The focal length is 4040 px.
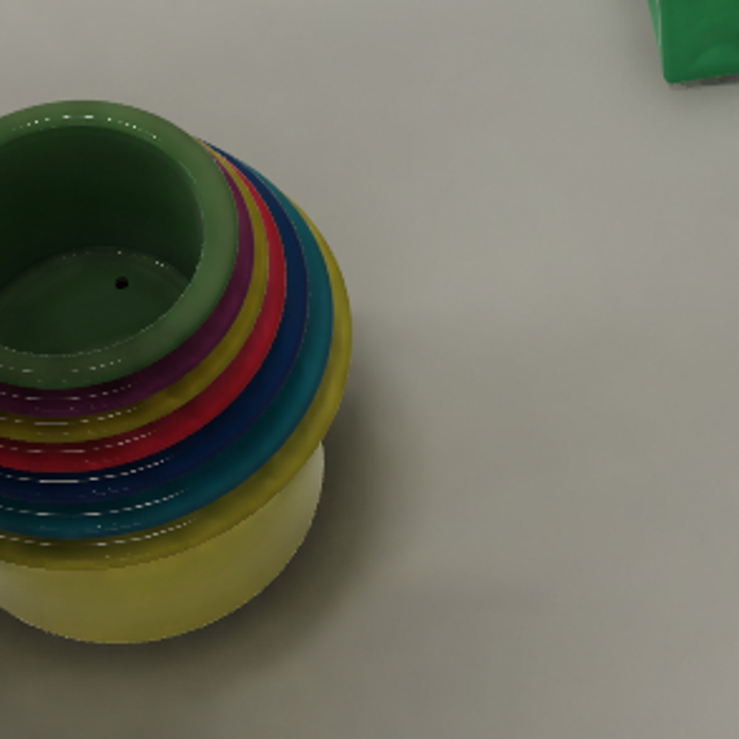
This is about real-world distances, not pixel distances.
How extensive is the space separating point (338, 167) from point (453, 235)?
1.06 inches

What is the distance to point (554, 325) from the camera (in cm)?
72.2

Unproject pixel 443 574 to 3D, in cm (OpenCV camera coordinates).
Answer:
(1.3, 3.5, 69.7)

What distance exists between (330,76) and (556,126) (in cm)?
4.4

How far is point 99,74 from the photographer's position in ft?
2.499

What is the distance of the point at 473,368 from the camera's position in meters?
0.719

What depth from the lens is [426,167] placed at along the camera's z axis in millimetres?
743

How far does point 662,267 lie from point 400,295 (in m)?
0.047

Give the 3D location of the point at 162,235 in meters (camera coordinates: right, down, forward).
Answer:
(-0.035, -0.023, 0.677)

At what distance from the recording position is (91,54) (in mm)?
764

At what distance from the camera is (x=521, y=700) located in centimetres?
68.2

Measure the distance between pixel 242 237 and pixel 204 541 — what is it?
50 mm

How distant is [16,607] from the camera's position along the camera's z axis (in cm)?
69.1

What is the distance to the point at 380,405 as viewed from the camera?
2.350 feet
